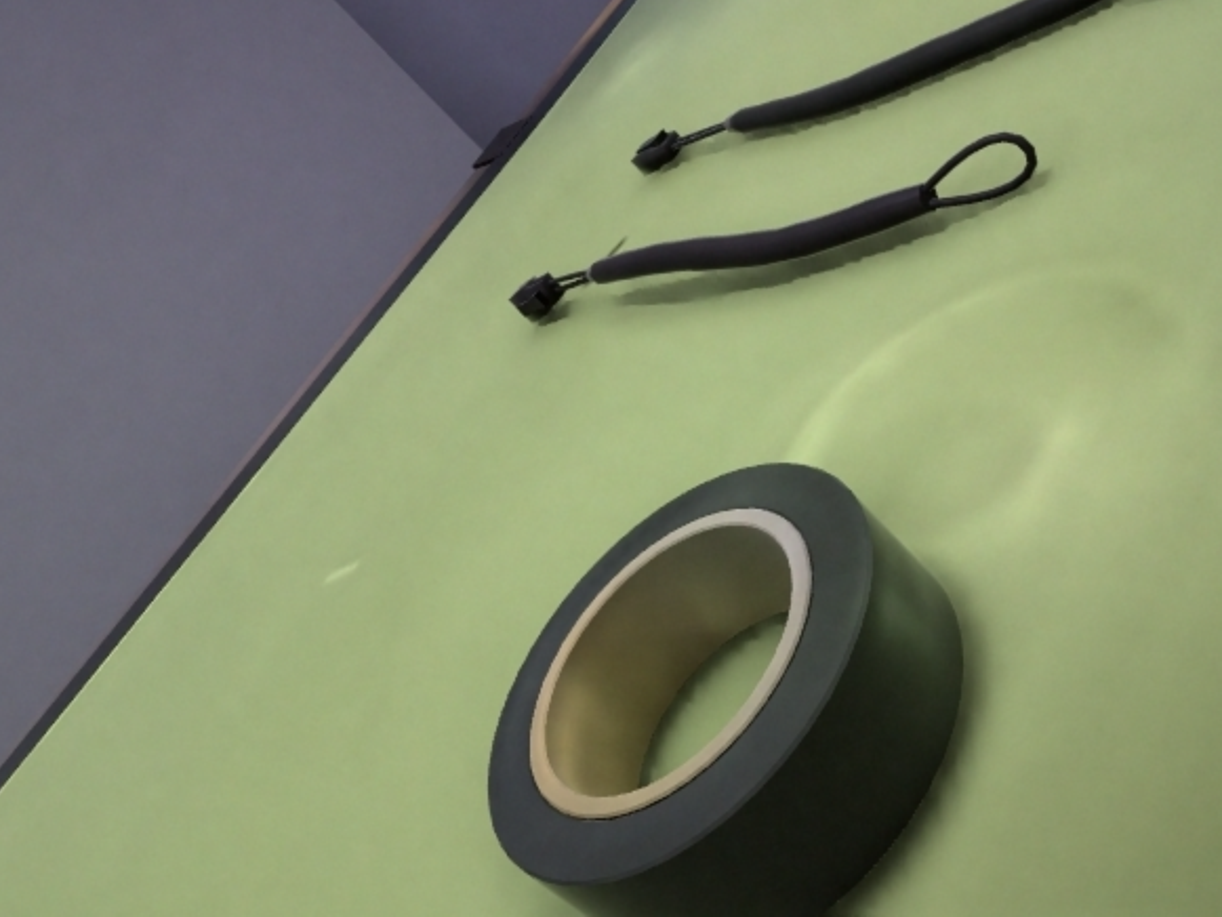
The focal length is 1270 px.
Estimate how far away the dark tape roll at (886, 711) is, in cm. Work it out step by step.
True span ≈ 5.2 cm
Opposite edges: (566, 902), (895, 536)
Span in pixels = √((895 − 566)² + (902 − 536)²) = 492 px
Distance = focal length × true span ÷ span in pixels = 1270 × 5.2 ÷ 492 = 13.4 cm
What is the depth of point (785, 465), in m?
0.157
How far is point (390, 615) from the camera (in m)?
0.264
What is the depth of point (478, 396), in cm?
31.8
